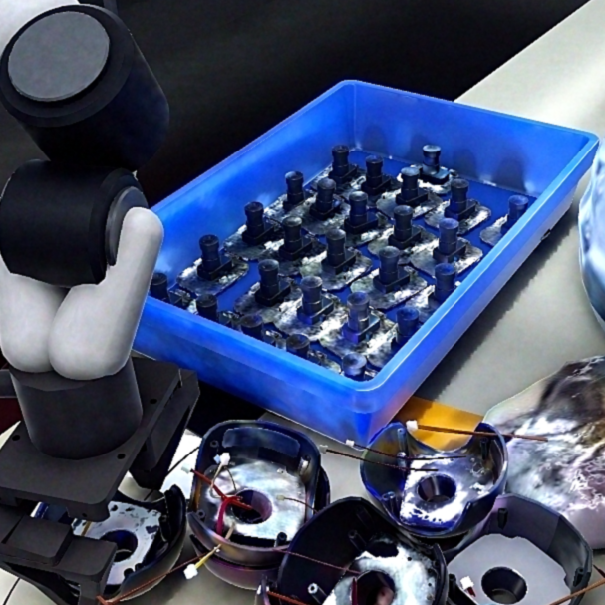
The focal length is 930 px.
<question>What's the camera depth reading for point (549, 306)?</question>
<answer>It's about 717 millimetres away.</answer>
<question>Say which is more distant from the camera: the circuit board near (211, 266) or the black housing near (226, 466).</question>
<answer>Looks like the circuit board.</answer>
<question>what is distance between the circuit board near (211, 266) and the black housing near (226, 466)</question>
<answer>Around 247 millimetres.</answer>
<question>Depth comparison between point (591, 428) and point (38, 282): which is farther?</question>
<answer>My answer is point (591, 428).</answer>
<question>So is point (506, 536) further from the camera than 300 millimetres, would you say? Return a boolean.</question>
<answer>true</answer>
